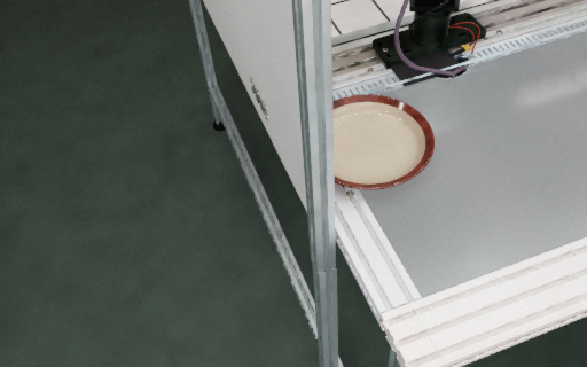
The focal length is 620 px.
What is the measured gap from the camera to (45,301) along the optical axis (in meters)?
1.736

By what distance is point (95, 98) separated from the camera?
7.493ft

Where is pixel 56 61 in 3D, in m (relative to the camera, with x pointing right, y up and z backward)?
(-0.930, 0.480, -2.441)

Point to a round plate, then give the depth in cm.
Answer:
(375,141), 96.9 cm

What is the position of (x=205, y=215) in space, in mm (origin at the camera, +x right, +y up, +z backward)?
(-268, -96, -1899)

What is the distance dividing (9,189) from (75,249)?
36.6 cm

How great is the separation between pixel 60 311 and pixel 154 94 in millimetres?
892

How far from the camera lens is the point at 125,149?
2.102m

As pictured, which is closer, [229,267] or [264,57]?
[264,57]

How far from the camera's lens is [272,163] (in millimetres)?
2020

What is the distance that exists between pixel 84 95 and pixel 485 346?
1917mm

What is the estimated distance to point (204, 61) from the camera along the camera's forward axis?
6.274ft

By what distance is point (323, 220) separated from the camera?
84.6 centimetres

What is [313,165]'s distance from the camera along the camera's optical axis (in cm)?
74.1

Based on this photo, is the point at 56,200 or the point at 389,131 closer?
the point at 389,131

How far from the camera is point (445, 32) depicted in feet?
3.568

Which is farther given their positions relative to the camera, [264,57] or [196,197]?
[196,197]

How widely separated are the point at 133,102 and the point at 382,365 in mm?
1301
